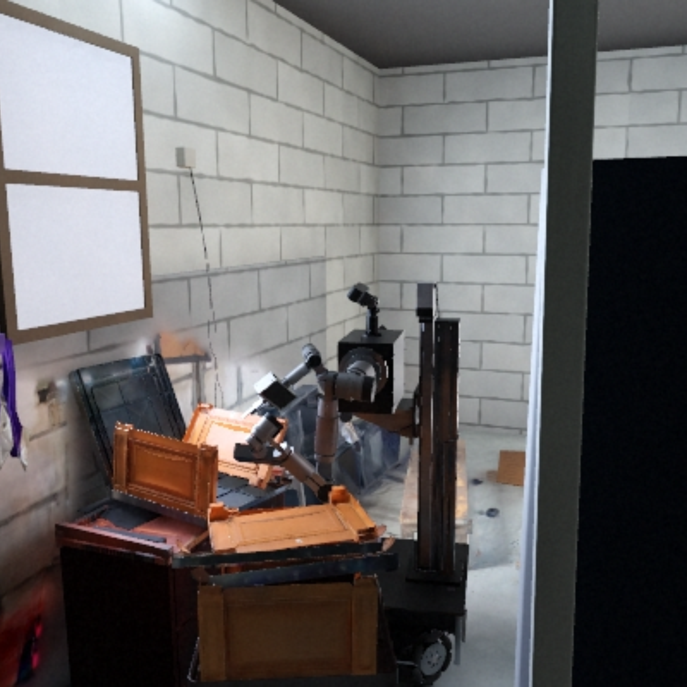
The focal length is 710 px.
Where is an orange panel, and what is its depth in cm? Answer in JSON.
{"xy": [292, 535], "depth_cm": 171.5}
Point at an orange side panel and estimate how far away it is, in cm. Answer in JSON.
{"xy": [182, 485], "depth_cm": 211.6}
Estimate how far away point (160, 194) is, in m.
2.766
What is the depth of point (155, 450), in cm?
215.9
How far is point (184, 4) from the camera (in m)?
2.847
